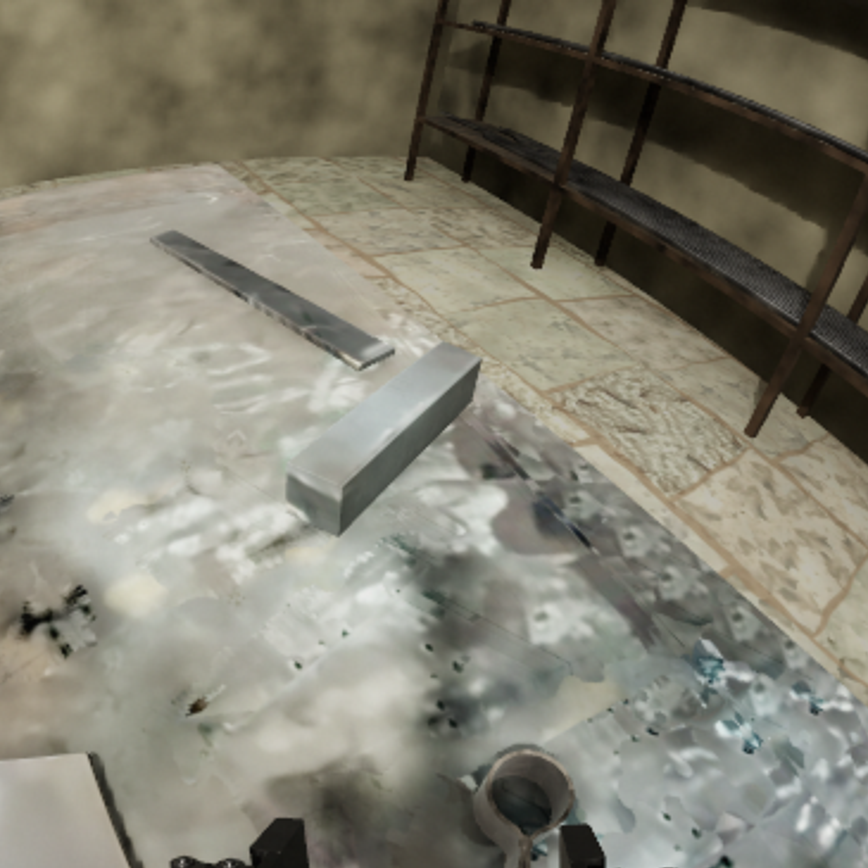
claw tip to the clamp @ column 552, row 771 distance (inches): 4.9
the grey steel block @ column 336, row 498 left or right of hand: left
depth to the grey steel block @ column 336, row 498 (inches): 12.7
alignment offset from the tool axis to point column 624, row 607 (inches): right by 3.7, up by 1.6
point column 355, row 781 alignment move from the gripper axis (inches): left by 1.6, down by 1.0
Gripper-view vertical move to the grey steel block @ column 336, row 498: up
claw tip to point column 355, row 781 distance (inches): 4.8
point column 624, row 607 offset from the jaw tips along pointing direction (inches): 8.3
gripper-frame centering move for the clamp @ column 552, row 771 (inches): right by 1.7, down by 0.8
